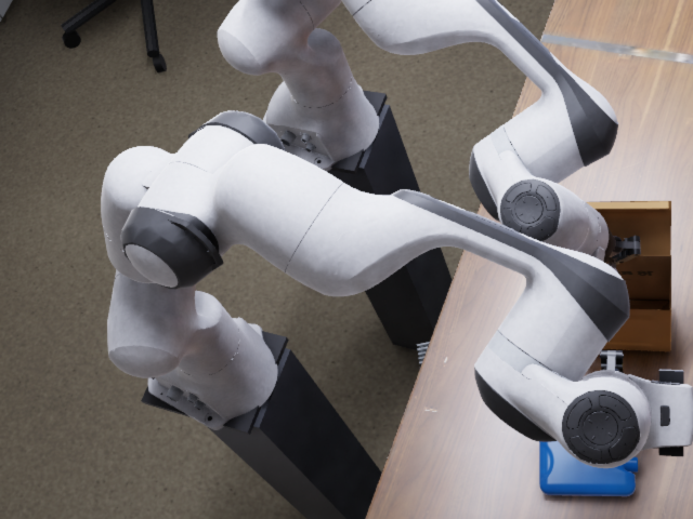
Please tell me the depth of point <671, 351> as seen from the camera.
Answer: 1.56 meters.
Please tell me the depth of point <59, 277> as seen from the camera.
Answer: 3.01 meters.
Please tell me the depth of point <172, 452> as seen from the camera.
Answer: 2.66 meters.
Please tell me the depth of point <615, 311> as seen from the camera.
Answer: 1.01 meters.
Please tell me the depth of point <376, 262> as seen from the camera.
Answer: 1.02 meters.
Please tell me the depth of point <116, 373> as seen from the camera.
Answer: 2.81 meters.
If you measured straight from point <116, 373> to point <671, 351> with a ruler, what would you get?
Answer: 1.67 meters.
